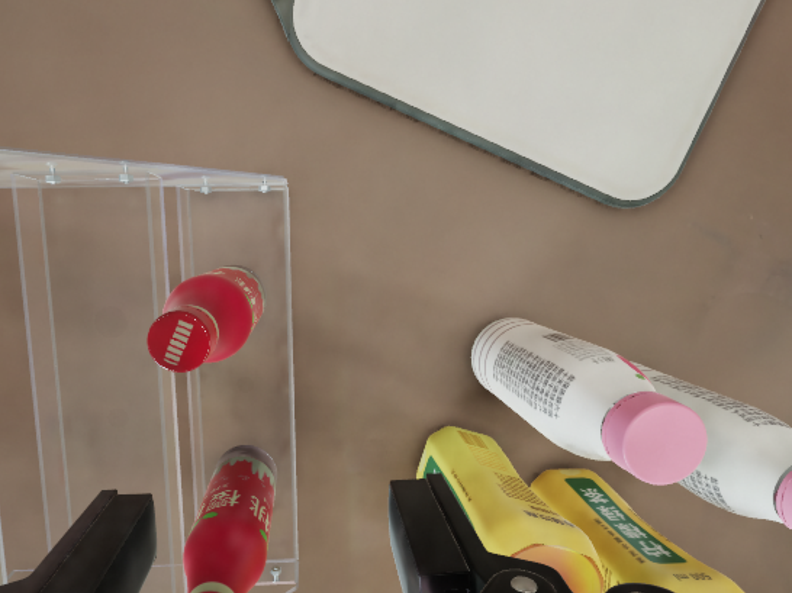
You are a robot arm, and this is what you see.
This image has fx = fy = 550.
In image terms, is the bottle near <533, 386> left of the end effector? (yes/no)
no
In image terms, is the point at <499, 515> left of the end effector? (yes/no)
no
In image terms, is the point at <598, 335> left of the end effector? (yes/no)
no
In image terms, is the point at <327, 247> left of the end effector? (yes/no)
no
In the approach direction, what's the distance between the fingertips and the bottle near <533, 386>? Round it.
5 inches
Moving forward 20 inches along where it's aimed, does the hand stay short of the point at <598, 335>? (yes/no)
no
